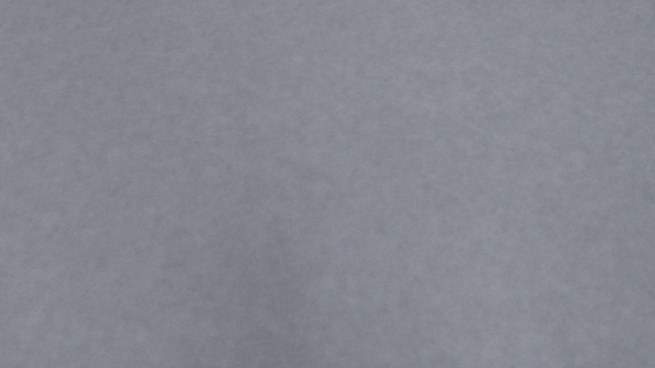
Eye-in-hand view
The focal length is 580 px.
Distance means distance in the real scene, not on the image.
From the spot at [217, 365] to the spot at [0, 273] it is 5.4 centimeters.
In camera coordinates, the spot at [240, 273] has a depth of 13.0 centimeters.
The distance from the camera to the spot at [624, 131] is 14.7 centimeters.
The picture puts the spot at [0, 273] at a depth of 13.0 centimeters.
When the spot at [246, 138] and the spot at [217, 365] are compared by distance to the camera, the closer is the spot at [217, 365].
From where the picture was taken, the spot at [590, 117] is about 14.9 centimeters away.
